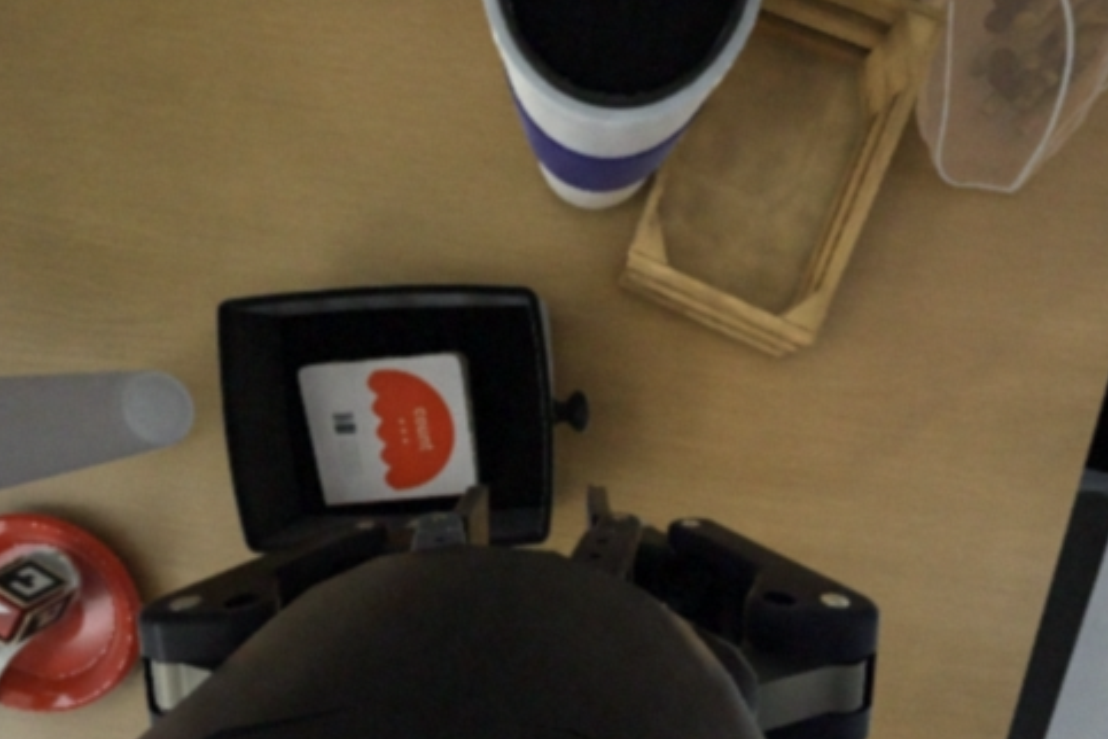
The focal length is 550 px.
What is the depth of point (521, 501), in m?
0.355
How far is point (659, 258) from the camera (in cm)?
29.0
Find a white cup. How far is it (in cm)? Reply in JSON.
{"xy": [595, 175], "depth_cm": 24.4}
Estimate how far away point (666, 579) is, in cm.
14.5
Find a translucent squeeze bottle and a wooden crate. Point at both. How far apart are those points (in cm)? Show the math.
Translucent squeeze bottle: at (86, 411), depth ≈ 26.8 cm
Wooden crate: at (776, 196), depth ≈ 33.0 cm
Gap across the image ≈ 38.3 cm
Depth gap = 33.0 - 26.8 = 6.2 cm
Distance = √(gap across the image² + depth gap²) = √(38.3² + 6.2²) = 38.8 cm
